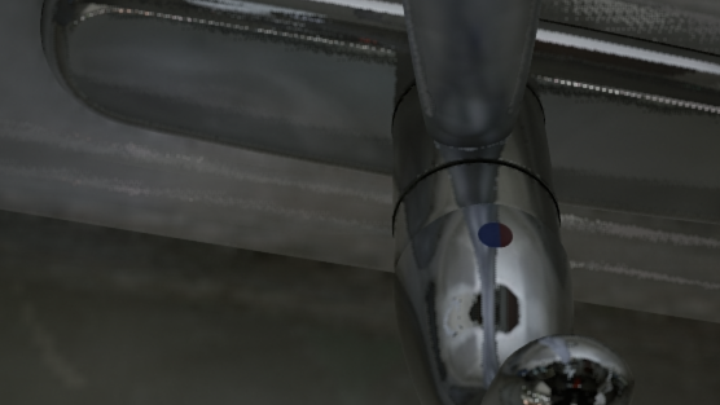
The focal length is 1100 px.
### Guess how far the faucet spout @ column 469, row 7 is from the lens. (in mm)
199

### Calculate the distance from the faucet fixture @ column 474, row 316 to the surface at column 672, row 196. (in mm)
134

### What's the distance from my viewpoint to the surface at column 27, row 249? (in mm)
398

